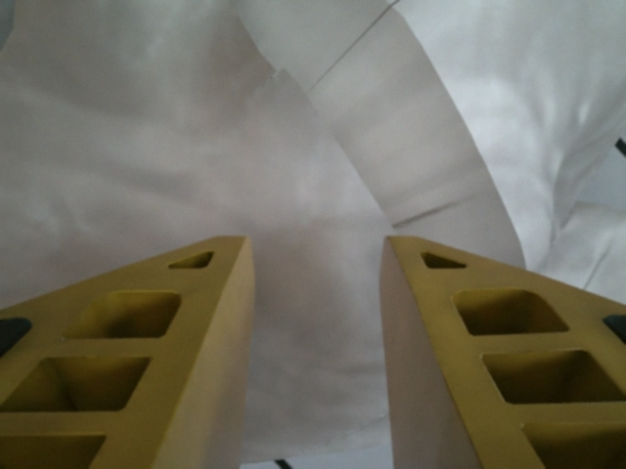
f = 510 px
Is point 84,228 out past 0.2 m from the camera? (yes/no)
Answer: No.
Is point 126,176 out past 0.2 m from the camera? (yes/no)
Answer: No.
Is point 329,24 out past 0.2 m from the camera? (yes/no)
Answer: No.
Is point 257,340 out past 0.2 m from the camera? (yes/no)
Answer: No.
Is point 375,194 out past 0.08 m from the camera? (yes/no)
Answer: Yes.
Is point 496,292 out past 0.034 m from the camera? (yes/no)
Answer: Yes.
